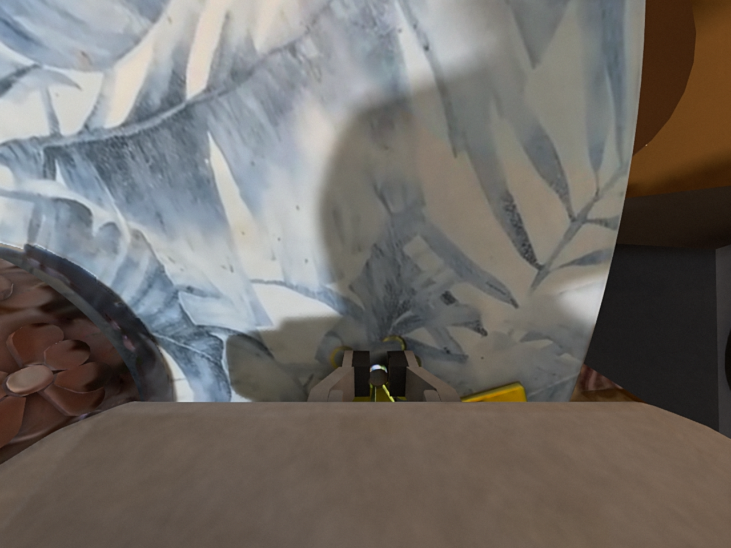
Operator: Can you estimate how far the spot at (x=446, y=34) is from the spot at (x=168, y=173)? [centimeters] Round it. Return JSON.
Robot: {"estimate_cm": 14}
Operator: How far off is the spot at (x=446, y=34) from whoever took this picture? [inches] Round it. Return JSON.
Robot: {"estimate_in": 4}
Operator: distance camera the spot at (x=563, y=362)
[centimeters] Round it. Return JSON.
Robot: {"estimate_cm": 13}
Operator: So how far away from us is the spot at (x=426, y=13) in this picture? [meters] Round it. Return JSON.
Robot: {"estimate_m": 0.09}
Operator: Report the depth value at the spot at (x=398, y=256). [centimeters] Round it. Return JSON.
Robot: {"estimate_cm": 11}
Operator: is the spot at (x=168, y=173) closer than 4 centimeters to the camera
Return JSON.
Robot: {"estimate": false}
